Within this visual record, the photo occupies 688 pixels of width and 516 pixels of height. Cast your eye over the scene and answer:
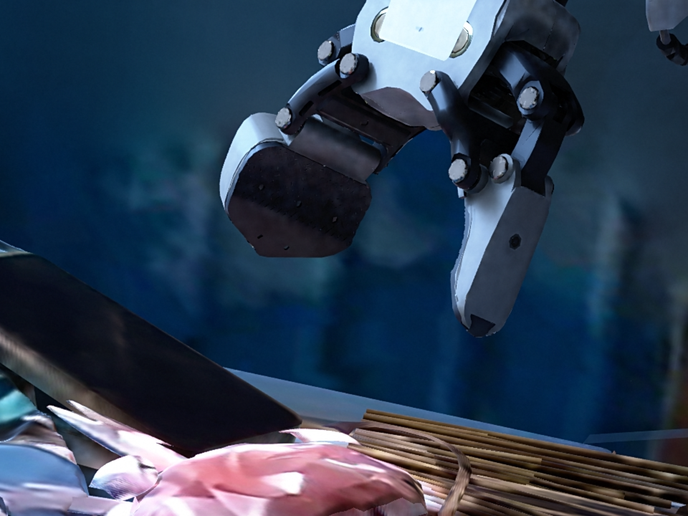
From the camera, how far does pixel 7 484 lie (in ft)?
2.236

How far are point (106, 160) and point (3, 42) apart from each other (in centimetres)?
10.7

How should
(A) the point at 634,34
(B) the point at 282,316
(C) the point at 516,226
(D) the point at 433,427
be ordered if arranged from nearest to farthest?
(C) the point at 516,226 < (D) the point at 433,427 < (A) the point at 634,34 < (B) the point at 282,316

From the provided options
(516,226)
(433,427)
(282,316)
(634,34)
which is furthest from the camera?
(282,316)

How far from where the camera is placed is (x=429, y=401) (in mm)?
1299

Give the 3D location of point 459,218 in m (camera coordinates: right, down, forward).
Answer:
(0.074, -0.025, 1.279)

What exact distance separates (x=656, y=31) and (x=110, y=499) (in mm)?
641

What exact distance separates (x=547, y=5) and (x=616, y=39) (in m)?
0.599

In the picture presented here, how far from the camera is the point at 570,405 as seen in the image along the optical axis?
4.177 feet

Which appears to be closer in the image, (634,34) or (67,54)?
(634,34)

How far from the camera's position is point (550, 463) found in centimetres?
77.3

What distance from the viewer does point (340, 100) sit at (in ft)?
2.264

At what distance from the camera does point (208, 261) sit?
4.366ft

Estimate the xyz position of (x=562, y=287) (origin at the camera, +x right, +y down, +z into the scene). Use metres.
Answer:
(0.139, 0.018, 1.265)

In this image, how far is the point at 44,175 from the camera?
4.452 feet

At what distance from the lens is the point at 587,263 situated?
4.130 feet

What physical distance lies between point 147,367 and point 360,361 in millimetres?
539

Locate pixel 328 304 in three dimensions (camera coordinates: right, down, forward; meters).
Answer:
(-0.010, 0.030, 1.311)

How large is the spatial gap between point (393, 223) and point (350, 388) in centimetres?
11.4

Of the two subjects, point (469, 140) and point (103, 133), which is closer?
point (469, 140)

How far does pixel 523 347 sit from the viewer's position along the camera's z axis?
127.7cm

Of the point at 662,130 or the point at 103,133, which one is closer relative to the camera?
the point at 662,130

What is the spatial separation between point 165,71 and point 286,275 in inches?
6.18
